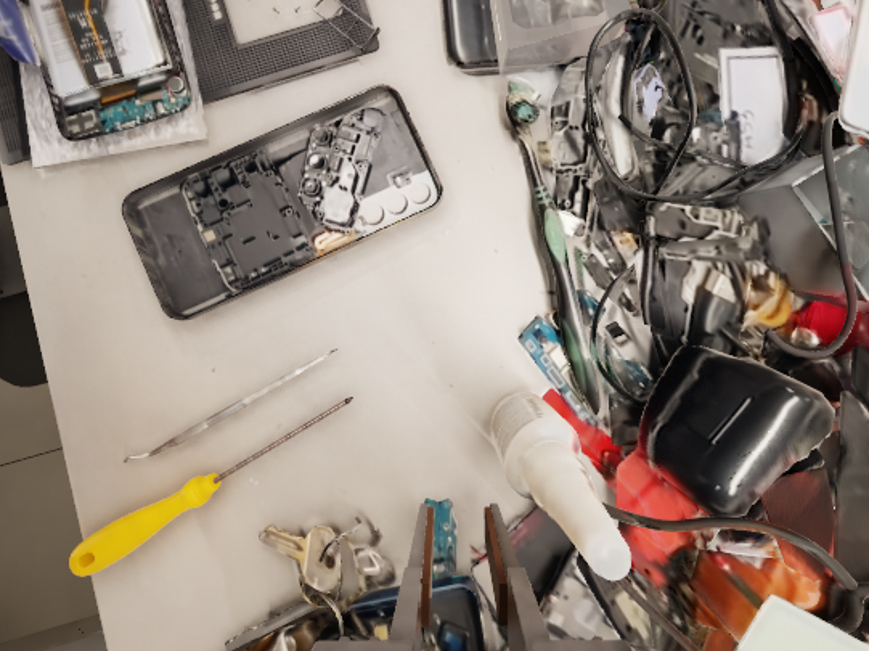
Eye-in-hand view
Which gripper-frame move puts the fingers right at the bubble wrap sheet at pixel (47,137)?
left 23.5 cm, up 20.1 cm and forward 1.9 cm
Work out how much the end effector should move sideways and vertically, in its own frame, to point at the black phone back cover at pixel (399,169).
left 3.4 cm and up 18.5 cm
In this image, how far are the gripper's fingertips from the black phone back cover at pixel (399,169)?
19.0 cm
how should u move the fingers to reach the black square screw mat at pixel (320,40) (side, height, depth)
left 8.1 cm, up 26.2 cm and forward 2.3 cm
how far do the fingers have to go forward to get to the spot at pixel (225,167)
1.9 cm
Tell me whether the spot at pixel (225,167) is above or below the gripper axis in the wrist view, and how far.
up 18.4 cm
